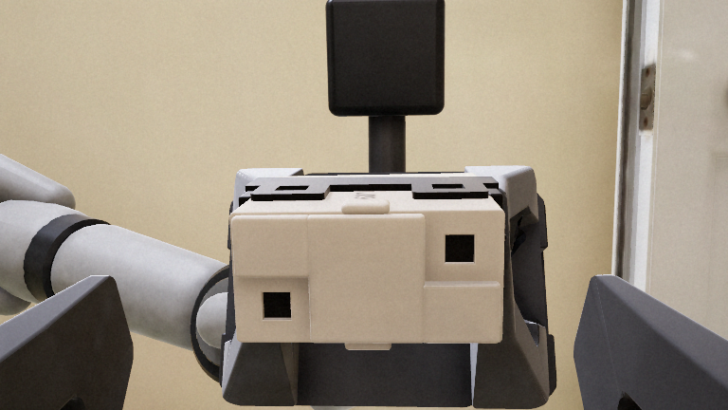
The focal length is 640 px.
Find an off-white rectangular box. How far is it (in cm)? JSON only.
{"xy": [415, 256], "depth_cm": 9.2}
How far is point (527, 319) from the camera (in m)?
0.18
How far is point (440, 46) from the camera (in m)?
0.22
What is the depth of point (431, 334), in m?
0.09
